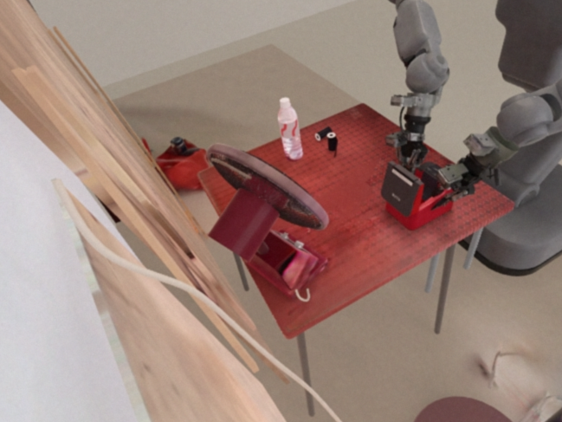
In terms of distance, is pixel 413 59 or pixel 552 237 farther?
pixel 552 237

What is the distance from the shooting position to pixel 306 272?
0.894 meters

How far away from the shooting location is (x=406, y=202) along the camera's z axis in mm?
901

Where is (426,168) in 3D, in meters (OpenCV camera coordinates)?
(0.395, -0.115, 0.975)

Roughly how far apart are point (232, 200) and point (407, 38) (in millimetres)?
643

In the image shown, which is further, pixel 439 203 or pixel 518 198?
pixel 518 198

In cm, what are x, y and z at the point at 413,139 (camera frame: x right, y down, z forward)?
(34.5, -18.5, 93.5)

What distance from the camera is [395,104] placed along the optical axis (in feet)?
2.943

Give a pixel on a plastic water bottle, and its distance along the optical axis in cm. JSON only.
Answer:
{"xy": [284, 120], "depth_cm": 114.1}

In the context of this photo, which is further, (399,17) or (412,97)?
(399,17)

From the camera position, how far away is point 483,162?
2.532ft

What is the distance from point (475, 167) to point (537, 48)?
57.9 centimetres

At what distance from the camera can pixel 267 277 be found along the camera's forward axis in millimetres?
928

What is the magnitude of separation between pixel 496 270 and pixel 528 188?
0.376m

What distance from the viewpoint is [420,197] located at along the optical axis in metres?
0.876

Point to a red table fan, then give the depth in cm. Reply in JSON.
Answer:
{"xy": [252, 228], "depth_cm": 72.2}

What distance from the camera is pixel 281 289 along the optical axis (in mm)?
904

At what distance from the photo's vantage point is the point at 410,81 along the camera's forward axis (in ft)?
2.975

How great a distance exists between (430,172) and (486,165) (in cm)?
19.4
